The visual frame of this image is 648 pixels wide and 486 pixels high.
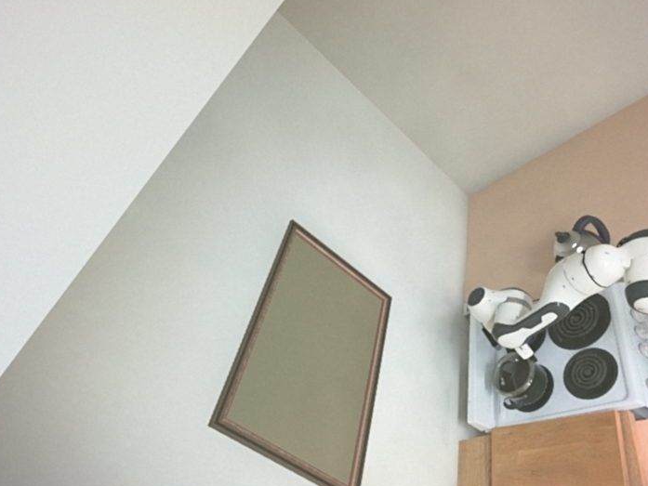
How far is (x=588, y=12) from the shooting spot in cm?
216.8

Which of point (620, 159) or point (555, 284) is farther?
point (620, 159)

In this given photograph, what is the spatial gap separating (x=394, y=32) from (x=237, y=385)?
6.143 feet

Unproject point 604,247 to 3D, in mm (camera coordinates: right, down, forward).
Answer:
(674, 11, 1175)

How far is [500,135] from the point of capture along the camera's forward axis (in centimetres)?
268.2

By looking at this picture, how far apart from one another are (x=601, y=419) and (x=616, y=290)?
49.6 cm

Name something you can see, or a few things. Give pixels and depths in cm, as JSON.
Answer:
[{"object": "dark pot", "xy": [528, 394], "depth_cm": 176.2}]

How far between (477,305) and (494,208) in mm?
1412

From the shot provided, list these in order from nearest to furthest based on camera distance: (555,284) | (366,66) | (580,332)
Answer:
1. (555,284)
2. (580,332)
3. (366,66)

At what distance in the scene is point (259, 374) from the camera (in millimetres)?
1486

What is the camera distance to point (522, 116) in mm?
2579

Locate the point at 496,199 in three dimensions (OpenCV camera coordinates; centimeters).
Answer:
(98.3, -24.8, 277.4)

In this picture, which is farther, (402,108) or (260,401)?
(402,108)

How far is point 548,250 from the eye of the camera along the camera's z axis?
7.333 feet

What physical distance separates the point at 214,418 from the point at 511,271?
1.606 meters

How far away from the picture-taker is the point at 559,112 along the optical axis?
2.520m

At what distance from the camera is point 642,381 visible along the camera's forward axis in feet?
5.175

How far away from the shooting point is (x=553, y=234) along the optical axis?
89.31 inches
